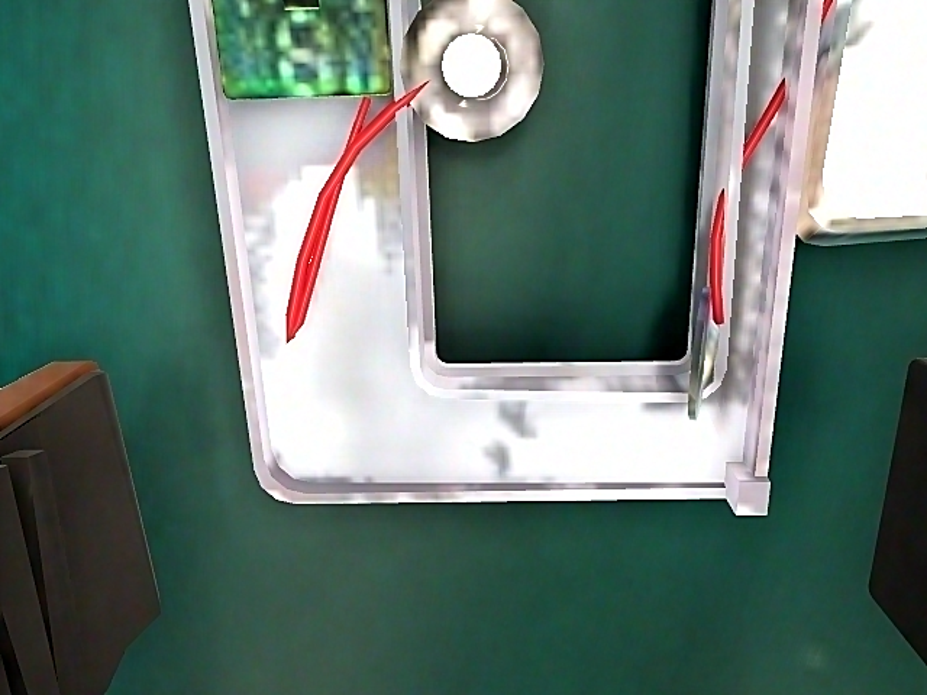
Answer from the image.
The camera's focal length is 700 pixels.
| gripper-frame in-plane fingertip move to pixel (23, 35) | Left 5.5 cm, up 4.2 cm. |
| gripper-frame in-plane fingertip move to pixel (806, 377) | Right 4.1 cm, up 0.0 cm. |
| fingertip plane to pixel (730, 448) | 2.1 cm. |
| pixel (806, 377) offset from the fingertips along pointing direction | 3.0 cm. |
